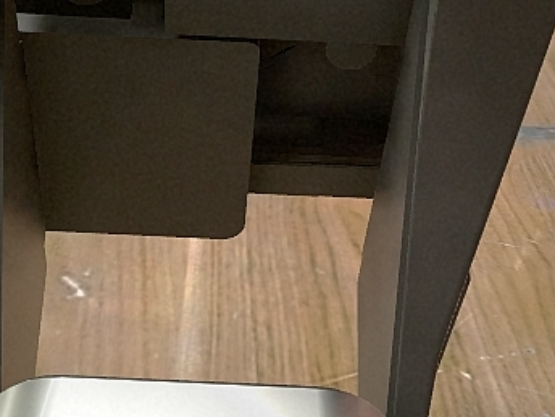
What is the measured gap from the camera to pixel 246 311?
502 mm

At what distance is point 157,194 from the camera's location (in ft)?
0.66

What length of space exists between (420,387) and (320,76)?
0.08 m

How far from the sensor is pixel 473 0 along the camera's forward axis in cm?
14.5

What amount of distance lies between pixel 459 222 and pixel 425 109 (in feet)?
0.06

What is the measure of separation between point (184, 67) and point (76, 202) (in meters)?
0.04

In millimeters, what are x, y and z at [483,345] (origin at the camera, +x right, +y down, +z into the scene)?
(97, 64, 488)

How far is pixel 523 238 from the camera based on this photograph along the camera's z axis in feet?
1.87

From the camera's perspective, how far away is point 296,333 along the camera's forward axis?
48.8cm

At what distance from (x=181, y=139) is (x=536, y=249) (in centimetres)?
40.6

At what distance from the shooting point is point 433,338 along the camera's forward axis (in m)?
0.15

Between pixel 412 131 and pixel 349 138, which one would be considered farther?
pixel 349 138

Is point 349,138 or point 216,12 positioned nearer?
point 216,12

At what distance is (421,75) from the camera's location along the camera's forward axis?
0.493 feet

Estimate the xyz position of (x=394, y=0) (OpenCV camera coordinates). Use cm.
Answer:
(1.9, -3.4, 16.8)

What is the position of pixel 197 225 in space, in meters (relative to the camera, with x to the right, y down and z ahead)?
(-0.016, 0.003, 0.206)

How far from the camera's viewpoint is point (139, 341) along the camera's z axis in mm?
477

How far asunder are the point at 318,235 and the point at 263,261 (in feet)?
0.13

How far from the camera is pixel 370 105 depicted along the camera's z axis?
0.688ft

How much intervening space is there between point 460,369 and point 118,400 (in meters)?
0.36
